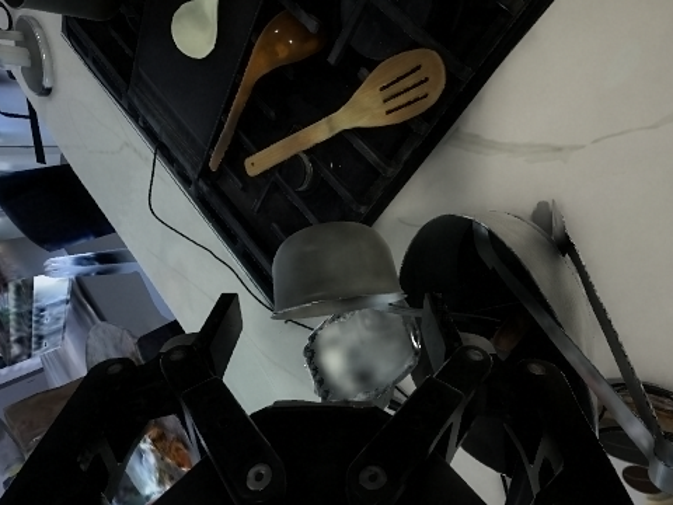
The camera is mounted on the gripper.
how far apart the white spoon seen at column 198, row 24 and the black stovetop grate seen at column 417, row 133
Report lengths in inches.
My estimate is 14.3 in.

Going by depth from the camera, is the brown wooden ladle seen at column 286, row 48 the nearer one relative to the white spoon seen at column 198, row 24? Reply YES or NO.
YES

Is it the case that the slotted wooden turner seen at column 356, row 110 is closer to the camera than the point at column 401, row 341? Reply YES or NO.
NO

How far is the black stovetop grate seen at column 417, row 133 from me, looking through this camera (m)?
It's roughly 0.372 m from the lens.

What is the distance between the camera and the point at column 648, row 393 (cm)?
It's roughly 30.6 cm from the lens.

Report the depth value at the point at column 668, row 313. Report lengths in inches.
That's 11.7 in.

